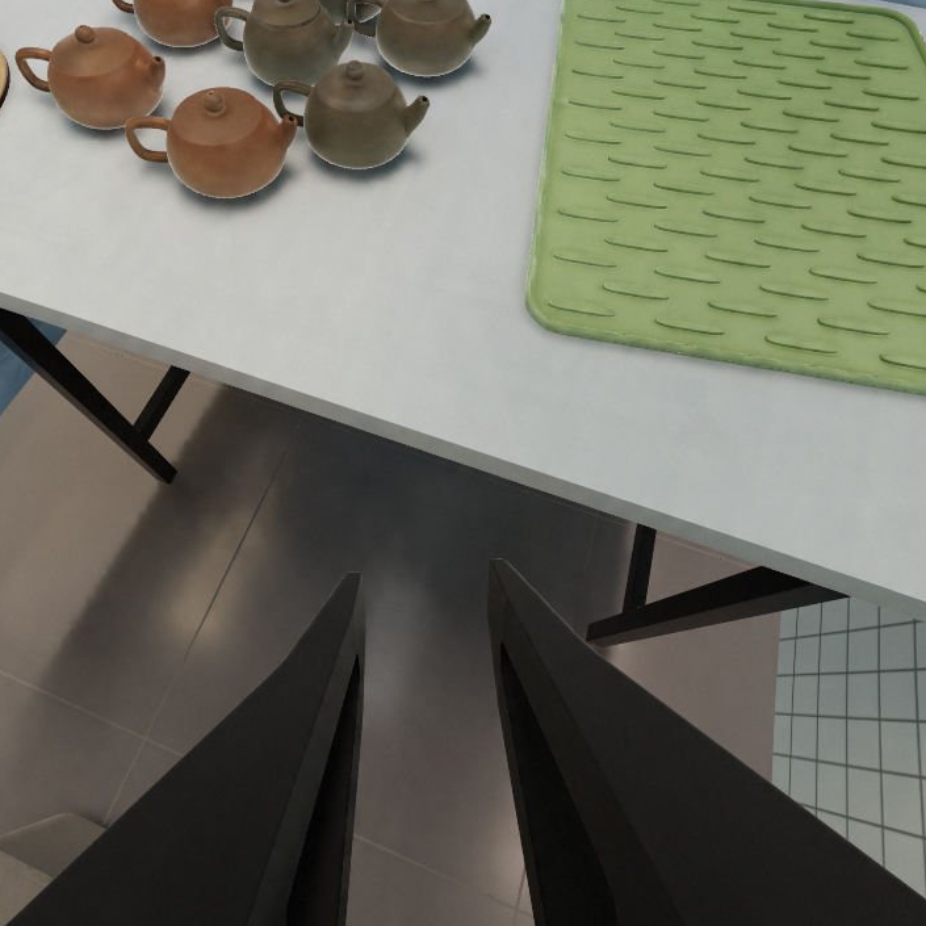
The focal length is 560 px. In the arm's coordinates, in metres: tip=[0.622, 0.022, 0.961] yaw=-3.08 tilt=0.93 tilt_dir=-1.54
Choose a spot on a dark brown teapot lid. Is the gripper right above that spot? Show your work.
Dark brown teapot lid: at (336, 92)
Spot straight below the gripper: (397, 678)
Gap right in the picture ≈ -0.038 m
Gap up in the picture ≈ 0.335 m
Picture right, in the arm's axes = (cos(yaw), sin(yaw)) = (cos(-3.08), sin(-3.08)) = (-0.998, -0.062)
Picture up, in the arm's axes = (-sin(yaw), cos(yaw)) = (0.062, -0.998)
Move = gap right * picture right + gap up * picture up = -0.038 * (-0.998, -0.062) + 0.335 * (0.062, -0.998) = (0.059, -0.332) m
Target = tip + move = (0.622, 0.022) + (0.059, -0.332) = (0.681, -0.310) m
Length of the move = sqrt(0.059^2 + (-0.332)^2) = 0.337 m
Lined up (within 0.02 m)? 0.337 >= 0.02, so no
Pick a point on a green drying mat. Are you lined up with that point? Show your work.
Green drying mat: at (667, 185)
Spot straight below the gripper: (397, 678)
Gap right in the picture ≈ 0.192 m
Gap up in the picture ≈ 0.295 m
Picture right, in the arm's axes = (cos(yaw), sin(yaw)) = (cos(-3.08), sin(-3.08)) = (-0.998, -0.062)
Picture up, in the arm's axes = (-sin(yaw), cos(yaw)) = (0.062, -0.998)
Move = gap right * picture right + gap up * picture up = 0.192 * (-0.998, -0.062) + 0.295 * (0.062, -0.998) = (-0.173, -0.306) m
Target = tip + move = (0.622, 0.022) + (-0.173, -0.306) = (0.449, -0.284) m
Length of the move = sqrt((-0.173)^2 + (-0.306)^2) = 0.352 m
Lined up (within 0.02 m)? 0.352 >= 0.02, so no
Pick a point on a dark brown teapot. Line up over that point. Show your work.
Dark brown teapot: at (443, 47)
Spot straight below the gripper: (397, 678)
Gap right in the picture ≈ 0.039 m
Gap up in the picture ≈ 0.416 m
Picture right, in the arm's axes = (cos(yaw), sin(yaw)) = (cos(-3.08), sin(-3.08)) = (-0.998, -0.062)
Picture up, in the arm's axes = (-sin(yaw), cos(yaw)) = (0.062, -0.998)
Move = gap right * picture right + gap up * picture up = 0.039 * (-0.998, -0.062) + 0.416 * (0.062, -0.998) = (-0.013, -0.418) m
Target = tip + move = (0.622, 0.022) + (-0.013, -0.418) = (0.609, -0.396) m
Length of the move = sqrt((-0.013)^2 + (-0.418)^2) = 0.418 m
Lined up before moving (within 0.02 m)? 0.418 >= 0.02, so no
